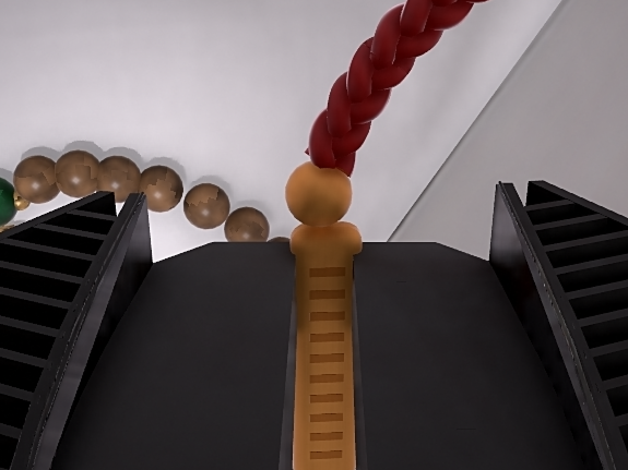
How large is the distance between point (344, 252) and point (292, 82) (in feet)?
0.336

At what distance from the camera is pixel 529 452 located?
0.065 metres

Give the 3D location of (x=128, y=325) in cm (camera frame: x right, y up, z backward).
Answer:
(-1.6, -0.8, -8.4)

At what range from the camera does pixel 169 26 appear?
18.8cm

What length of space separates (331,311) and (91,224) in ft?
0.087

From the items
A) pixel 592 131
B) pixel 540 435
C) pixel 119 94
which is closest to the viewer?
pixel 540 435

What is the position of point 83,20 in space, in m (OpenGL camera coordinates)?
(-0.043, 0.040, -0.185)

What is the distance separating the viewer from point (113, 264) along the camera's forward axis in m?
0.081

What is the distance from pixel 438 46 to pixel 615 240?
11.8cm

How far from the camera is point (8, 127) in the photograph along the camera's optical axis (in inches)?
7.69

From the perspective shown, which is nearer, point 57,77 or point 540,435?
point 540,435

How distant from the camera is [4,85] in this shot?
0.191 meters

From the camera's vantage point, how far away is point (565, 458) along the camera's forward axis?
0.210 ft

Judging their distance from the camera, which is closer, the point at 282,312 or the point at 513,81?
the point at 282,312

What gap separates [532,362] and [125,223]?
1.44 inches

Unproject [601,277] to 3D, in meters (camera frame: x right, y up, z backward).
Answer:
(0.023, -0.003, -0.079)

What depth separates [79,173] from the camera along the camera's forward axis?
0.630 ft

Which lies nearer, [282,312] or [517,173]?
[282,312]

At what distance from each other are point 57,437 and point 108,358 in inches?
0.62

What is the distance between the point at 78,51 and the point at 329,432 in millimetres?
108

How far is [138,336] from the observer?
0.268 ft

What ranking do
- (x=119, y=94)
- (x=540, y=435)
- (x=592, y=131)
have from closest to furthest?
(x=540, y=435), (x=592, y=131), (x=119, y=94)

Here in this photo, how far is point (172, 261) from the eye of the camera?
9.8cm
